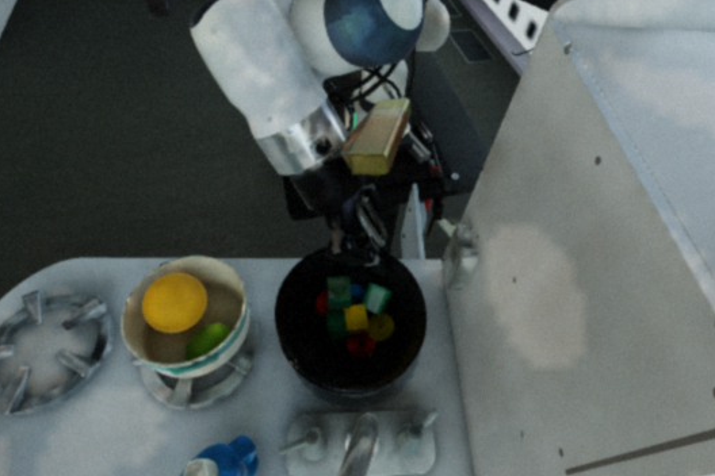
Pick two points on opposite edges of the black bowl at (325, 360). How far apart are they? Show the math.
True size ≈ 17.1 cm
Edges: (275, 318), (426, 318)
Size in the image = 426 - 275 = 151 px
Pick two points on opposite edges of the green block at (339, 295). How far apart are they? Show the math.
True size ≈ 3.9 cm
Edges: (338, 277), (340, 309)
Size in the image = √((340 - 338)² + (309 - 277)²) = 32 px
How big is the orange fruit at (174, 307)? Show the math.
True size ≈ 6.3 cm
Edges: (174, 273), (174, 332)
Size in the image = 332 - 273 = 59 px
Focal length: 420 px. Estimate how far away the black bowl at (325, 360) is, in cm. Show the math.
Distance from the camera = focal length · true size / size in the image = 420 · 17.1 / 151 = 47.6 cm
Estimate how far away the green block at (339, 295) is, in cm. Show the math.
Distance from the camera = focal length · true size / size in the image = 420 · 3.9 / 32 = 51.2 cm
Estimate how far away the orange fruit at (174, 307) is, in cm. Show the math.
Distance from the camera = focal length · true size / size in the image = 420 · 6.3 / 59 = 44.8 cm
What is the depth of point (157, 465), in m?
0.427
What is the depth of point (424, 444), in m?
0.448
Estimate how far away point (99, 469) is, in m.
0.420
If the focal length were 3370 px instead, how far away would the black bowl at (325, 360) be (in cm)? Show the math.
Distance from the camera = focal length · true size / size in the image = 3370 · 17.1 / 151 = 381.6 cm
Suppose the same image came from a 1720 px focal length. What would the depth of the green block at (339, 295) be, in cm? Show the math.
Distance from the camera = focal length · true size / size in the image = 1720 · 3.9 / 32 = 209.6 cm
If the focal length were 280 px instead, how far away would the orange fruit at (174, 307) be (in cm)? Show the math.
Distance from the camera = focal length · true size / size in the image = 280 · 6.3 / 59 = 29.9 cm
